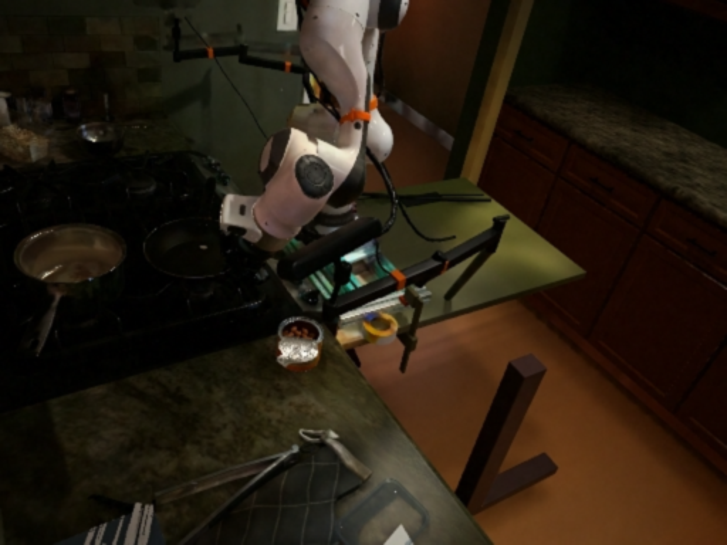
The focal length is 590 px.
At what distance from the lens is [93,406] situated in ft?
3.246

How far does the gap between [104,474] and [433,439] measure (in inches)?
58.55

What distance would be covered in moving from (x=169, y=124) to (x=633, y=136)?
182.6cm

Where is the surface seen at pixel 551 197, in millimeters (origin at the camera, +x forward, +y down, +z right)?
(2594, -326, 824)

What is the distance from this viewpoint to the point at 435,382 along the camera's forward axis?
95.55 inches

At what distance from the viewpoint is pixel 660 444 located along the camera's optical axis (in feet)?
7.712

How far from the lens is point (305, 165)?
912 millimetres

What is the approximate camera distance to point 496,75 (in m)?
2.599

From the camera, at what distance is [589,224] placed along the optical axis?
245.8cm

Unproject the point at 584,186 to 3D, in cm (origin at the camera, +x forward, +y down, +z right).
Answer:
(244.0, -35.4, 90.9)

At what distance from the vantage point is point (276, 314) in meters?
1.228

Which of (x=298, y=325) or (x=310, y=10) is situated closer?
(x=310, y=10)

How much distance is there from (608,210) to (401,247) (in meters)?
1.077

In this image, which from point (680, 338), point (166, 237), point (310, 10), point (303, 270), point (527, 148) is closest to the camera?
point (303, 270)

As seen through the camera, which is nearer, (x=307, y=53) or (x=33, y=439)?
(x=33, y=439)

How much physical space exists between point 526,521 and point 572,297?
3.386ft

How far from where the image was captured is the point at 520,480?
194.1 centimetres
